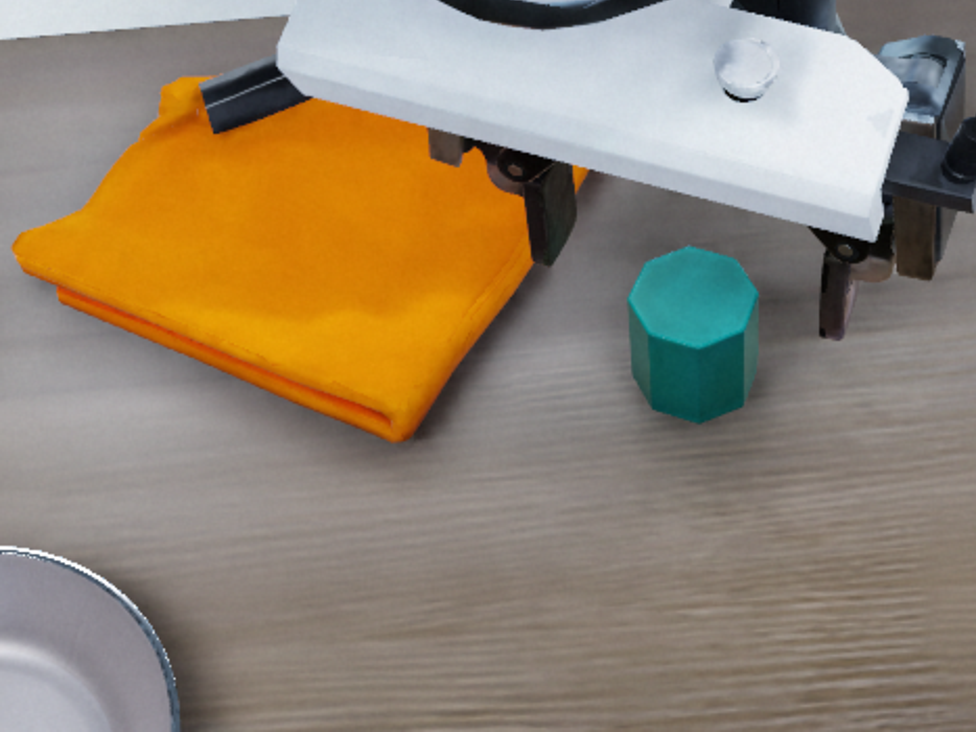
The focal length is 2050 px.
Not the length, the width: how wide is the green octagonal cylinder? -> The green octagonal cylinder: about 1.6 inches.
How far back from the lens is the green octagonal cylinder? -> Around 24.6 inches.
